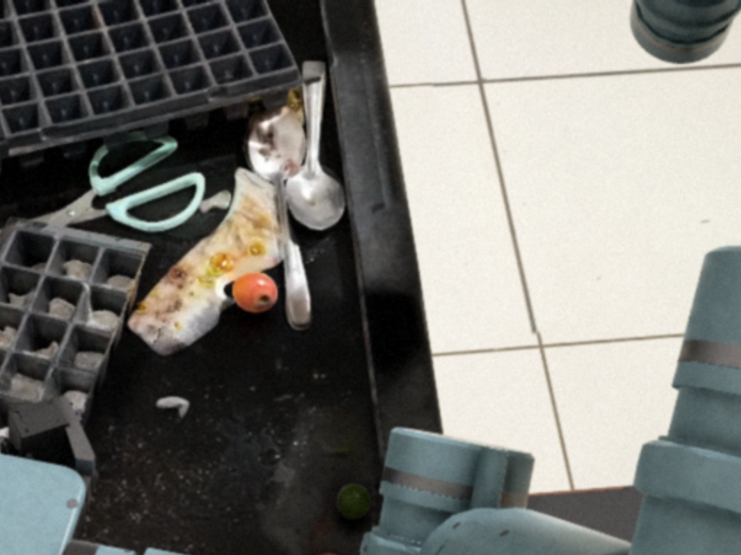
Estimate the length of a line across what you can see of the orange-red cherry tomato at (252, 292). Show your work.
Physical size ≈ 2.6 cm
Endpoints: (232, 292), (277, 292)
Size in the image = 277 − 232 = 45 px
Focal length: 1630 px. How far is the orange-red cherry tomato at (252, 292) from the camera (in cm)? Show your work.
Distance from the camera = focal length × physical size / size in the image = 1630 × 2.6 / 45 = 94.2 cm
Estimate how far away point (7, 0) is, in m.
1.061
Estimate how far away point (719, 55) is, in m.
2.254
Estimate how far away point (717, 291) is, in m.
0.461
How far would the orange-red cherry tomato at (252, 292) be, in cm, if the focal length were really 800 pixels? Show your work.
Distance from the camera = focal length × physical size / size in the image = 800 × 2.6 / 45 = 46.2 cm
